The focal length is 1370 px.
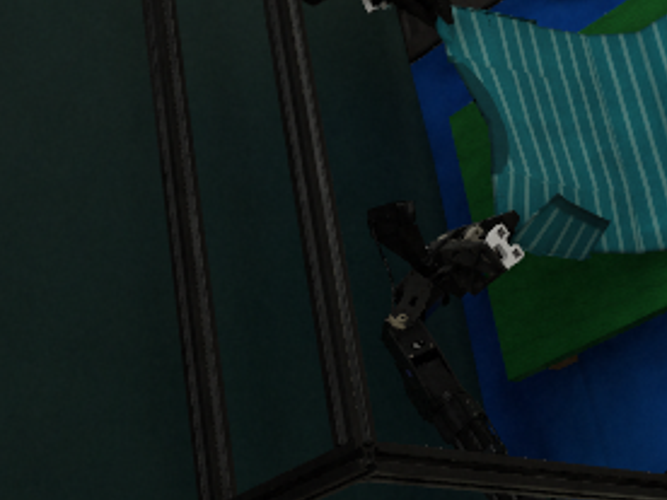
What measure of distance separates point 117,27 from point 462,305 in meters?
0.69

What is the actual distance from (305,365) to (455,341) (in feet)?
1.04

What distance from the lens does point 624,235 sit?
1.74 m

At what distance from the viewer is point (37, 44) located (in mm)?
1817

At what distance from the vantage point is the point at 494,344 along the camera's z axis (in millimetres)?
2113

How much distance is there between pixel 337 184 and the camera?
2.12 m

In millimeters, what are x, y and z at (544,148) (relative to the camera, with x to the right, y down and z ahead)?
(267, -128, 1726)

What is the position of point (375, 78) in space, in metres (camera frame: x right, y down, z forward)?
(0.071, -0.288, 2.293)

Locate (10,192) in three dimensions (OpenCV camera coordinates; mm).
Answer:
(-396, -71, 1683)

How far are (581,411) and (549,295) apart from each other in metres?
0.18

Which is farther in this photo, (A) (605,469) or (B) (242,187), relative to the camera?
(B) (242,187)

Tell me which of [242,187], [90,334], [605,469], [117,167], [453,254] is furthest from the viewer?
[242,187]

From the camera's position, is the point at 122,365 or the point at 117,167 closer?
the point at 122,365

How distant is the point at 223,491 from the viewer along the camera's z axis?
93.0 centimetres

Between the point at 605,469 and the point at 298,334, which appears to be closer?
the point at 605,469

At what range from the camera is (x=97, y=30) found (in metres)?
1.90

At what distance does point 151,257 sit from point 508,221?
19.00 inches

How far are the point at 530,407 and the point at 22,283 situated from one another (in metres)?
0.80

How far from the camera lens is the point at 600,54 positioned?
1.86 meters

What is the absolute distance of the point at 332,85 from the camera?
221.3cm

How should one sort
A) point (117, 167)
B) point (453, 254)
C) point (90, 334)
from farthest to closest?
point (117, 167)
point (90, 334)
point (453, 254)

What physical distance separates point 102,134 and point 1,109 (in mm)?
152

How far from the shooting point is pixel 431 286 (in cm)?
154.3
